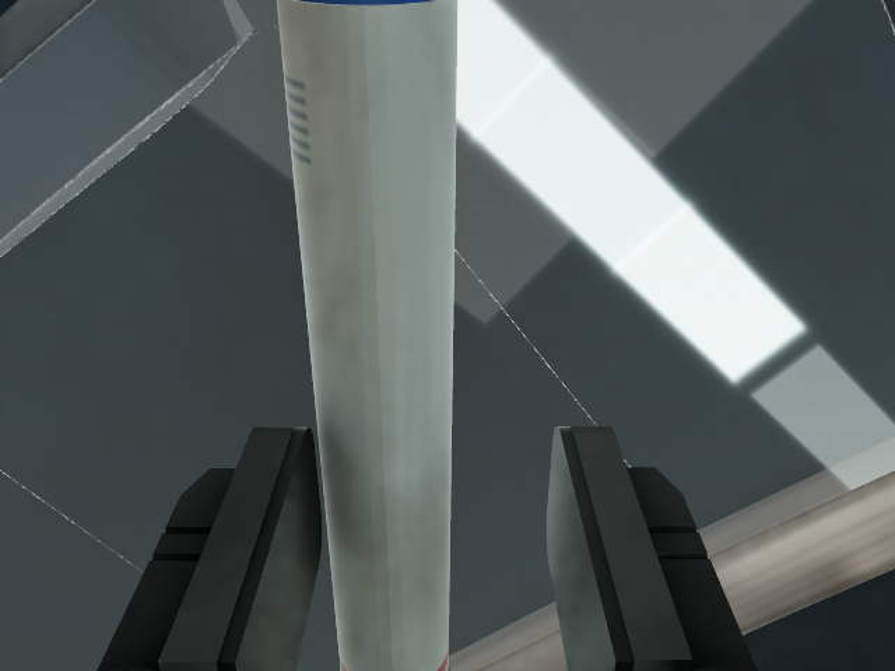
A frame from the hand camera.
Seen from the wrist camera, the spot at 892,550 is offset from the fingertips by 3 inches to the right.
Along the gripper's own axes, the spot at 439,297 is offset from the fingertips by 0 inches to the right, 1 inch up and 0 inches forward.
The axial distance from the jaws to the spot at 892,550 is 1 inch.
